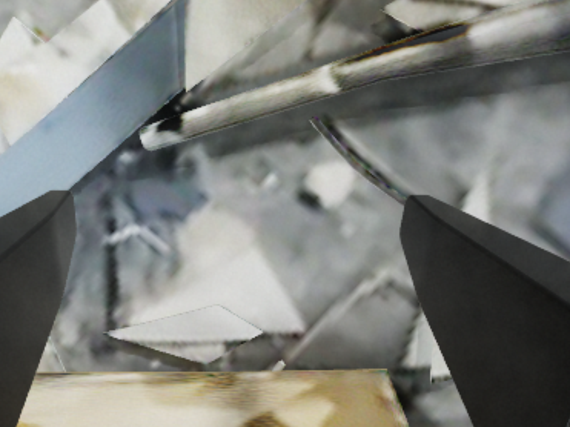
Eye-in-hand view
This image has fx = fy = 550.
Operator: How far left/right must the TCP travel to sit in line with the long thin rod at pixel (567, 13)? Report lengths in cm. Number only. Count right as positive.
Robot: +9.1
Operator: For a straight-on approach to point (62, 386), what lateral and vertical repositioning does the gripper need first? Report lengths in cm. Number only. Positive means right and up.
Robot: (-4.9, -6.6)
Operator: How far apart are the jaw tips and point (324, 77)? Report lengths in cm. Number only.
Robot: 6.1
Operator: What is the remaining forward travel for the fingers to reach the long thin rod at pixel (567, 13)? Report lengths in cm. Number only.
Robot: 5.2
Operator: In the eye-in-hand camera, how far vertically is the long thin rod at pixel (567, 13) from the gripper's approach line? Report lengths in cm. Number only. Use signs: + is up.
Robot: +3.1
